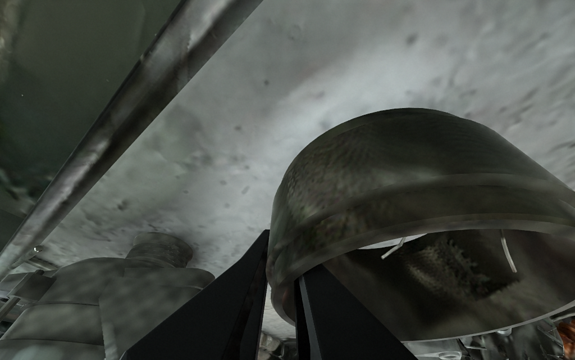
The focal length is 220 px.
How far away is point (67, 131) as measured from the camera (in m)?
1.09

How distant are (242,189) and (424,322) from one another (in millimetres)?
141

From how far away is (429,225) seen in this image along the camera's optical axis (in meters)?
0.05

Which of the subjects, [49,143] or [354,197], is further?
[49,143]

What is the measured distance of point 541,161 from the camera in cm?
14.7

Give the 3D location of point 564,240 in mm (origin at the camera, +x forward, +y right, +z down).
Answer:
(67, 84, 18)

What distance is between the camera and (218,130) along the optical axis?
140mm

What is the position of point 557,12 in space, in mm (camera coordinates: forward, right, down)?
(97, 119, -74)

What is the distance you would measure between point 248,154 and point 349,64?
8.2 cm

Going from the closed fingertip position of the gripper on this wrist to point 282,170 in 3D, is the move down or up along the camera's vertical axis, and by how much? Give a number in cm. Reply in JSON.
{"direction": "up", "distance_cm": 3.8}

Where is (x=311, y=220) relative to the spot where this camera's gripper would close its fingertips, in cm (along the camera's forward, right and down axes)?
(-4.7, 1.0, -1.8)

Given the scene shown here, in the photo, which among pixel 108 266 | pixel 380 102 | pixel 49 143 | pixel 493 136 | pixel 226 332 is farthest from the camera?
pixel 49 143

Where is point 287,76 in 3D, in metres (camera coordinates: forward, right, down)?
(0.118, 0.000, -0.055)

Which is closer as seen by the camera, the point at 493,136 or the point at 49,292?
the point at 493,136

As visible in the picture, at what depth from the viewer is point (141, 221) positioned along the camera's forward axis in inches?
8.06

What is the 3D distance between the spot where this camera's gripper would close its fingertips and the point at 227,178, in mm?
74

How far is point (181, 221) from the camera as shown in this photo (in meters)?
0.20

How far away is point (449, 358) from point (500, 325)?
0.641 ft

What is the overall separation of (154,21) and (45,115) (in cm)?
75.9

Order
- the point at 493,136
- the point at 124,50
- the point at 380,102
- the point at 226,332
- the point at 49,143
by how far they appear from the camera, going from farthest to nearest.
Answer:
the point at 49,143
the point at 124,50
the point at 380,102
the point at 493,136
the point at 226,332

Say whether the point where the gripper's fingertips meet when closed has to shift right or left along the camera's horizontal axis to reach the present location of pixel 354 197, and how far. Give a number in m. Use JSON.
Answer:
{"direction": "right", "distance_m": 0.021}

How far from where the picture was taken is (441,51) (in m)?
0.11

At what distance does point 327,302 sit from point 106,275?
0.16 m

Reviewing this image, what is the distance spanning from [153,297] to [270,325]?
318 millimetres

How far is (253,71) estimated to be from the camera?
0.12 meters

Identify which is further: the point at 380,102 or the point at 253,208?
the point at 253,208

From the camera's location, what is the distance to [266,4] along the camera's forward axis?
0.323 feet
